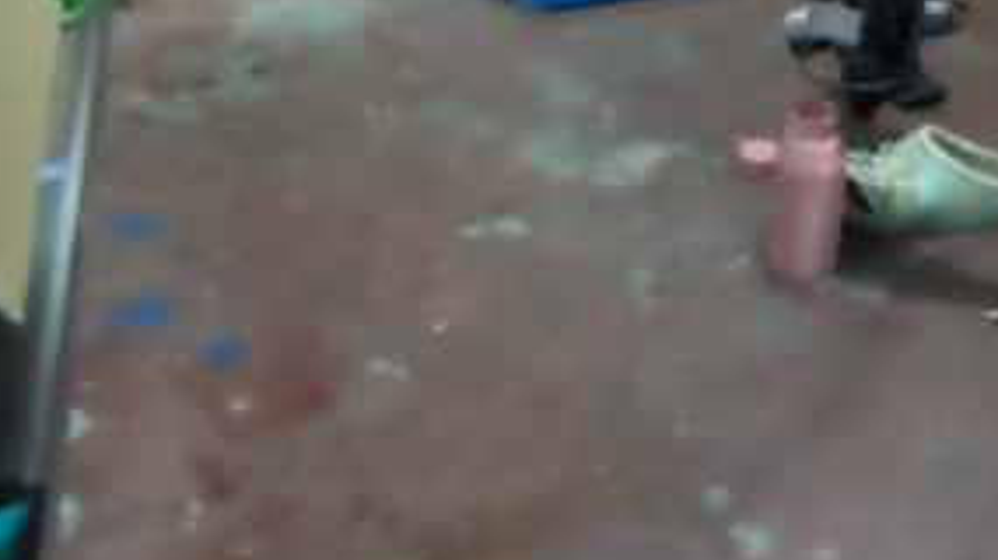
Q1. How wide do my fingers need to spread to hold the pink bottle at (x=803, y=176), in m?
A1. Around 0.07 metres across.

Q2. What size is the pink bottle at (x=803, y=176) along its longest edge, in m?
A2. Around 0.20 metres long.

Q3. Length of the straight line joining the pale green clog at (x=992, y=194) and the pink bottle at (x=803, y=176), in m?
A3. Around 0.27 metres.

